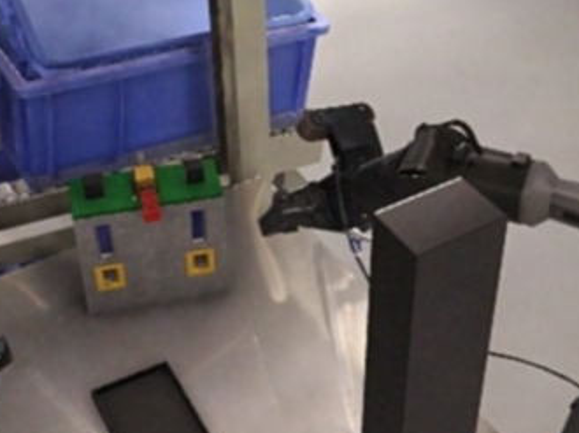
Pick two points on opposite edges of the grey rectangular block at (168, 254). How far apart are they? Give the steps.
Actual size ≈ 17.1 cm
Edge pixels: (81, 268), (225, 246)
Size in the image = √((225 - 81)² + (268 - 246)²) = 146 px
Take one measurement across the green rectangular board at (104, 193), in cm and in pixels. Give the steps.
Actual size ≈ 7.2 cm
Edge pixels: (70, 198), (133, 189)
Size in the image = √((133 - 70)² + (198 - 189)²) = 64 px
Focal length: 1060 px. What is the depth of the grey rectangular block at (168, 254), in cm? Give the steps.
Depth = focal length × actual size / size in the image = 1060 × 17.1 / 146 = 124.2 cm
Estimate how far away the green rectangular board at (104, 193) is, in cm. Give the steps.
Depth = focal length × actual size / size in the image = 1060 × 7.2 / 64 = 119.2 cm
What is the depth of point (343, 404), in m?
1.17
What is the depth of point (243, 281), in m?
1.33
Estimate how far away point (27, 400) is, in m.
1.18
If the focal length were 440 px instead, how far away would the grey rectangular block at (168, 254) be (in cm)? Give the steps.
Depth = focal length × actual size / size in the image = 440 × 17.1 / 146 = 51.5 cm
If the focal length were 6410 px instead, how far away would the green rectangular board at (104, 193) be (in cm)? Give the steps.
Depth = focal length × actual size / size in the image = 6410 × 7.2 / 64 = 721.1 cm
